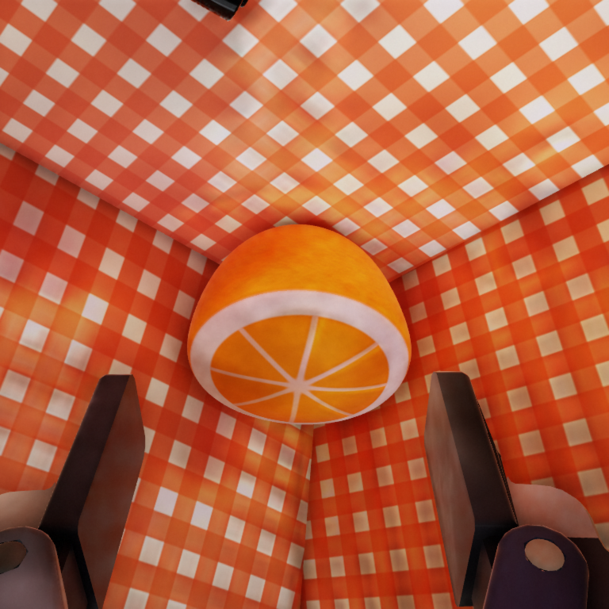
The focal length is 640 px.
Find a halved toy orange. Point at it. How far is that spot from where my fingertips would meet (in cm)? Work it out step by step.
Where the fingertips would meet: at (286, 394), depth ~ 13.5 cm
Halved toy orange: at (285, 342), depth ~ 14.0 cm
Forward = object depth - fingertip depth = 14.0 - 13.5 = 0.5 cm
Right of the fingertips ~ 0.0 cm
Down from the fingertips ~ -1.1 cm
Straight-line distance = sqrt(forward**2 + right**2 + down**2) = sqrt(0.5**2 + 0.0**2 + (-1.1)**2) = 1.2 cm
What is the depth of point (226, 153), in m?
0.149
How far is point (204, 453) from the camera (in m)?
0.168
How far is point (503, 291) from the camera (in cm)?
15.6
